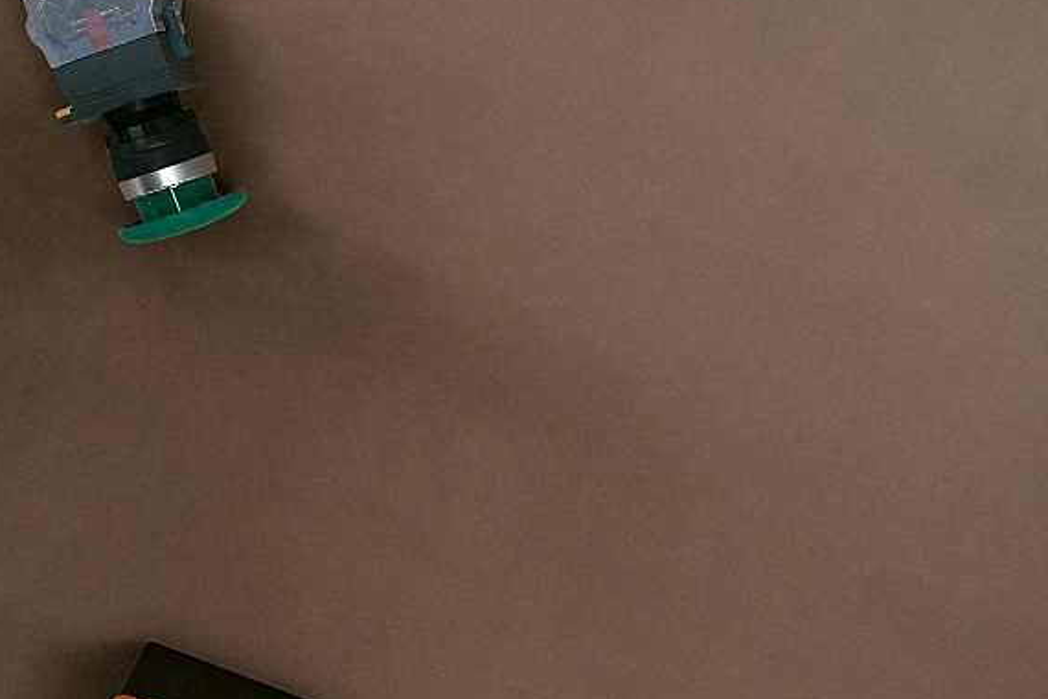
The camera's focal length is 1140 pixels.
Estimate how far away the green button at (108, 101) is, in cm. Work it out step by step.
True size ≈ 4.1 cm
Edge pixels: (59, 119), (194, 71)
Size in the image = √((194 - 59)² + (119 - 71)²) = 143 px
Depth = focal length × true size / size in the image = 1140 × 4.1 / 143 = 32.7 cm
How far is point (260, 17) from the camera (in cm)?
33.7
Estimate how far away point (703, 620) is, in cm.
40.5
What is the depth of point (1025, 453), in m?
0.381
